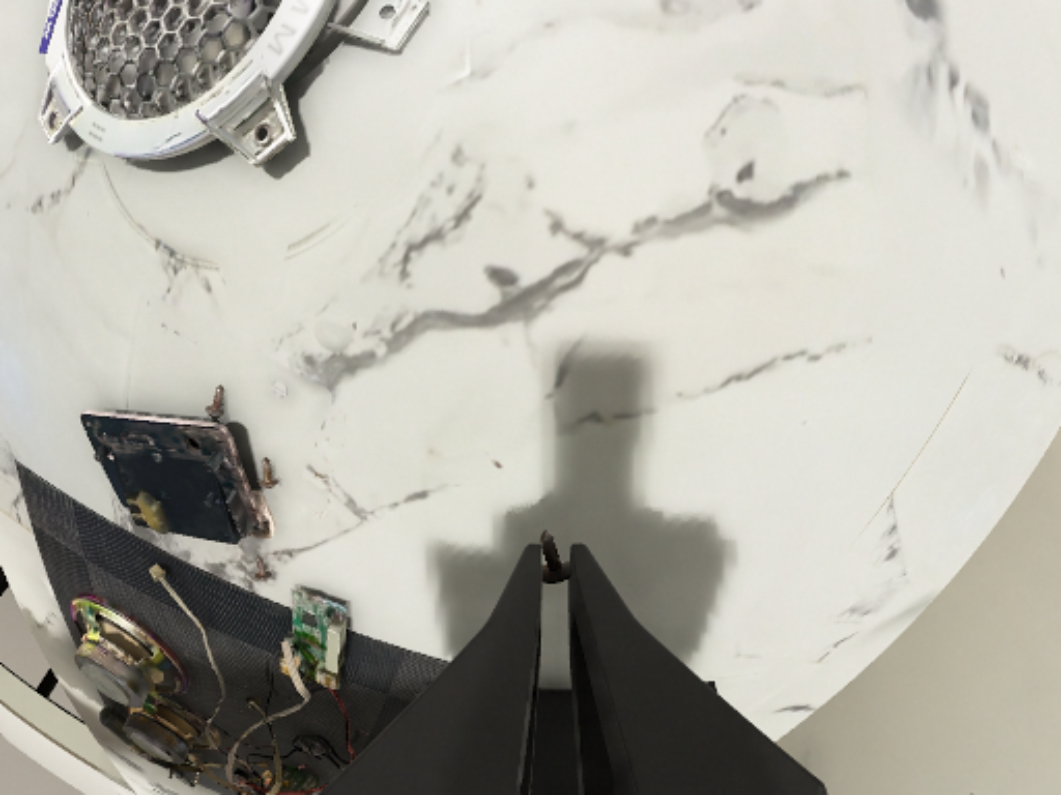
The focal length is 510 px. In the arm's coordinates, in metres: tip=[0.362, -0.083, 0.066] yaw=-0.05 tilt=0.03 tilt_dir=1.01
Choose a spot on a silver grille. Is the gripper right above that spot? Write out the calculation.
Silver grille: at (334, 32)
Going straight down, the gripper lands at: (548, 444)
Error right in the image ≈ -0.053 m
Error up in the image ≈ 0.119 m
Image right, in the arm's axes = (cos(yaw), sin(yaw)) = (cos(-0.05), sin(-0.05)) = (0.999, -0.050)
Image up, in the arm's axes = (-sin(yaw), cos(yaw)) = (0.050, 0.999)
Move = error right * image right + error up * image up = -0.053 * (0.999, -0.050) + 0.119 * (0.050, 0.999) = (-0.047, 0.122) m
Target = tip + move = (0.362, -0.083) + (-0.047, 0.122) = (0.315, 0.039) m
Length of the move = sqrt((-0.047)^2 + 0.122^2) = 0.131 m
Lined up (within 0.02 m)? 0.131 >= 0.02, so no
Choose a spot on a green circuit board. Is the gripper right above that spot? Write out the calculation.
Green circuit board: at (309, 615)
Going straight down, the gripper lands at: (548, 444)
Error right in the image ≈ -0.097 m
Error up in the image ≈ -0.081 m
Image right, in the arm's axes = (cos(yaw), sin(yaw)) = (cos(-0.05), sin(-0.05)) = (0.999, -0.050)
Image up, in the arm's axes = (-sin(yaw), cos(yaw)) = (0.050, 0.999)
Move = error right * image right + error up * image up = -0.097 * (0.999, -0.050) + (-0.081) * (0.050, 0.999) = (-0.101, -0.076) m
Target = tip + move = (0.362, -0.083) + (-0.101, -0.076) = (0.261, -0.159) m
Length of the move = sqrt((-0.101)^2 + (-0.076)^2) = 0.126 m
Lined up (within 0.02 m)? 0.126 >= 0.02, so no
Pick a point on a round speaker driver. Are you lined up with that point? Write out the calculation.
Round speaker driver: at (112, 665)
Going straight down, the gripper lands at: (548, 444)
Error right in the image ≈ -0.236 m
Error up in the image ≈ -0.133 m
Image right, in the arm's axes = (cos(yaw), sin(yaw)) = (cos(-0.05), sin(-0.05)) = (0.999, -0.050)
Image up, in the arm's axes = (-sin(yaw), cos(yaw)) = (0.050, 0.999)
Move = error right * image right + error up * image up = -0.236 * (0.999, -0.050) + (-0.133) * (0.050, 0.999) = (-0.242, -0.121) m
Target = tip + move = (0.362, -0.083) + (-0.242, -0.121) = (0.120, -0.204) m
Length of the move = sqrt((-0.242)^2 + (-0.121)^2) = 0.271 m
Lined up (within 0.02 m)? 0.271 >= 0.02, so no
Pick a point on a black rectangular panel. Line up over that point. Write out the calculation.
Black rectangular panel: at (164, 462)
Going straight down, the gripper lands at: (548, 444)
Error right in the image ≈ -0.135 m
Error up in the image ≈ -0.005 m
Image right, in the arm's axes = (cos(yaw), sin(yaw)) = (cos(-0.05), sin(-0.05)) = (0.999, -0.050)
Image up, in the arm's axes = (-sin(yaw), cos(yaw)) = (0.050, 0.999)
Move = error right * image right + error up * image up = -0.135 * (0.999, -0.050) + (-0.005) * (0.050, 0.999) = (-0.135, 0.002) m
Target = tip + move = (0.362, -0.083) + (-0.135, 0.002) = (0.227, -0.081) m
Length of the move = sqrt((-0.135)^2 + 0.002^2) = 0.135 m
Lined up before the move (within 0.02 m)? 0.135 >= 0.02, so no
